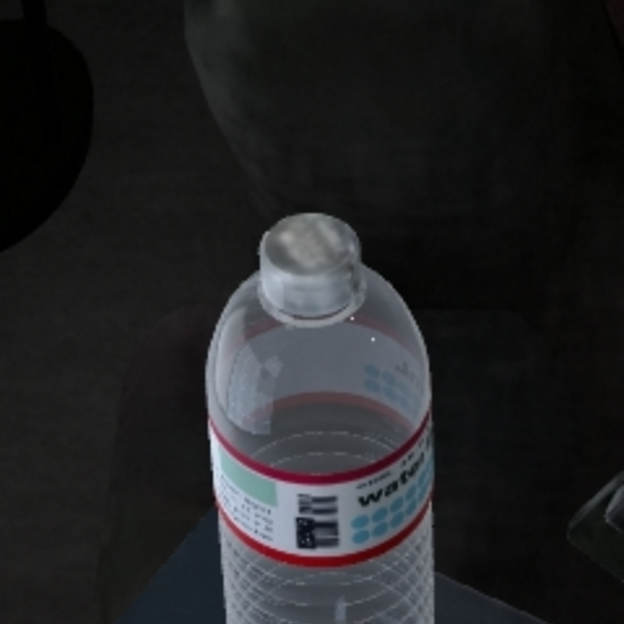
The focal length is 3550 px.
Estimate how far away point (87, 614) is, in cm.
237.3
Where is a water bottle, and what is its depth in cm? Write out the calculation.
Position in the image: (300, 479)
Endpoints: (218, 518), (430, 508)
Size in the image = √((430 − 218)² + (518 − 508)²) = 212 px
Real size ≈ 6.1 cm
Distance from the camera = focal length × real size ÷ size in the image = 3550 × 6.1 ÷ 212 = 102.1 cm
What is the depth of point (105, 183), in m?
2.650
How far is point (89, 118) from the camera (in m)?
2.664
